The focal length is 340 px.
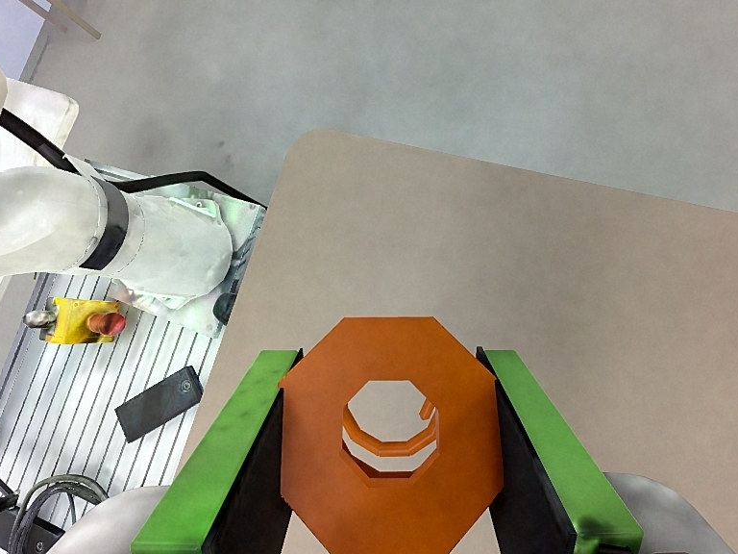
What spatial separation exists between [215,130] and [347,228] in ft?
5.063

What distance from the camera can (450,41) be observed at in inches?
53.34

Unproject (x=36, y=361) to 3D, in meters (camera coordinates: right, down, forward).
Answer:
(-0.615, 0.156, 0.680)

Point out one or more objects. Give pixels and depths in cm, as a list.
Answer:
- stop switch (64,323): 56.4 cm
- orange octagonal coil (319,495): 5.4 cm

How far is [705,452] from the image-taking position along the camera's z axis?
0.267 m

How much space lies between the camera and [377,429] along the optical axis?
349 millimetres

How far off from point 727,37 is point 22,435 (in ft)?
7.113

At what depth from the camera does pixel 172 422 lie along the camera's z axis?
22.89 inches

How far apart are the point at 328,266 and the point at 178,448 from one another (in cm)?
42.8

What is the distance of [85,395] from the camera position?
0.638m

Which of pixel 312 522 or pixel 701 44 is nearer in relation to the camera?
pixel 312 522

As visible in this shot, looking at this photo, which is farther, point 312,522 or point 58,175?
point 58,175

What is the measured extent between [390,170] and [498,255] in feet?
0.498

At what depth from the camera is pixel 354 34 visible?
1.490 meters

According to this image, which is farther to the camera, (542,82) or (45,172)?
(542,82)

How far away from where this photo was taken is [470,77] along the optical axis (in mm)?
1309

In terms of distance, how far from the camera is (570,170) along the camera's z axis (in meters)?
1.153

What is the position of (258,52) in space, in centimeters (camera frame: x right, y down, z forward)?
(-50.5, -104.4, 162.6)
